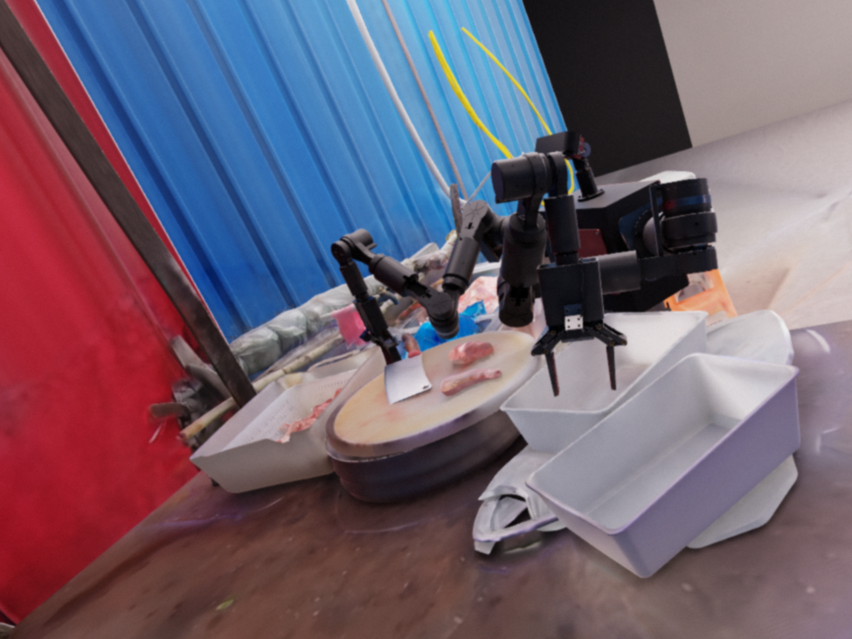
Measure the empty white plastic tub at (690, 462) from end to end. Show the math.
True size ≈ 33.8 cm
Endpoints: (578, 535), (779, 363)
Size in the image = √((779 - 578)² + (535 - 363)²) = 265 px
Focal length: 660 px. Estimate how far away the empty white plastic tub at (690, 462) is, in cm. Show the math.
Depth = focal length × true size / size in the image = 660 × 33.8 / 265 = 84.2 cm
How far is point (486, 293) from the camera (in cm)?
247.1
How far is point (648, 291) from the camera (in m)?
1.519
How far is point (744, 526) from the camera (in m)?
0.775
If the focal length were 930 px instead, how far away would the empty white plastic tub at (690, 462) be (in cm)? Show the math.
Depth = focal length × true size / size in the image = 930 × 33.8 / 265 = 118.6 cm
